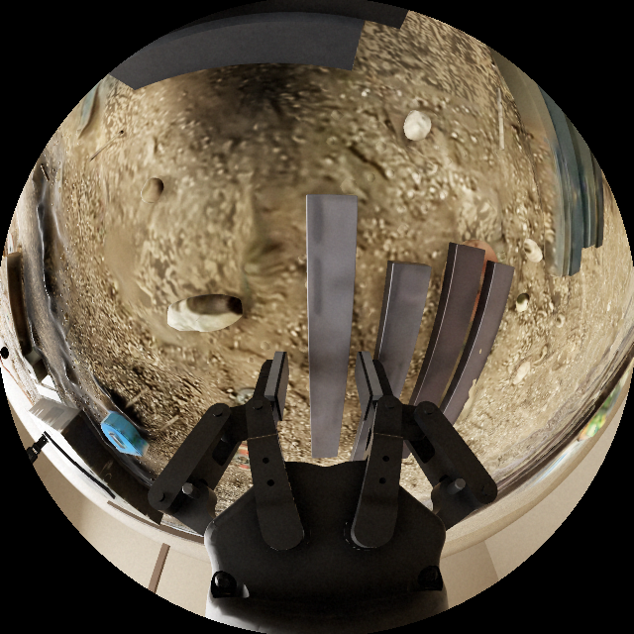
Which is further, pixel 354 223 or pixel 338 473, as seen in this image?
pixel 354 223

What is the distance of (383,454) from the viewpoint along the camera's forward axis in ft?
0.218

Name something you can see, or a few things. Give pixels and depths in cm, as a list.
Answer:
- small stone (213,315): 11.9 cm
- blue tape measure (132,440): 17.1 cm
- grey purple metal bar (338,249): 10.4 cm

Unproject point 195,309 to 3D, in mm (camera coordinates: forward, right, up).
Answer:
(118, -72, 4)

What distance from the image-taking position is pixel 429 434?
0.077m

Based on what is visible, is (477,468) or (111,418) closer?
(477,468)

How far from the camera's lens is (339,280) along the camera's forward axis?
0.111m

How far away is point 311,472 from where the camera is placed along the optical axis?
0.067 metres

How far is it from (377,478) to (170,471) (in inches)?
3.05

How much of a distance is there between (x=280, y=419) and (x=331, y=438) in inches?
3.22

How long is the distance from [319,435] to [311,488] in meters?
0.112

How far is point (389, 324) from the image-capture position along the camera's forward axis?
0.123m

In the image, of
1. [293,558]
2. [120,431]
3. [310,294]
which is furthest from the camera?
[120,431]

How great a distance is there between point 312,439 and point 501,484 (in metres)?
0.538

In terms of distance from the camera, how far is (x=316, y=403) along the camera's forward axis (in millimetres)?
148

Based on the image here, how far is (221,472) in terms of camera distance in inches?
3.10

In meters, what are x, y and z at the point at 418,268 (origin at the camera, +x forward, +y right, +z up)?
(0.110, 0.055, 0.026)

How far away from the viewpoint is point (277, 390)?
10.2 centimetres
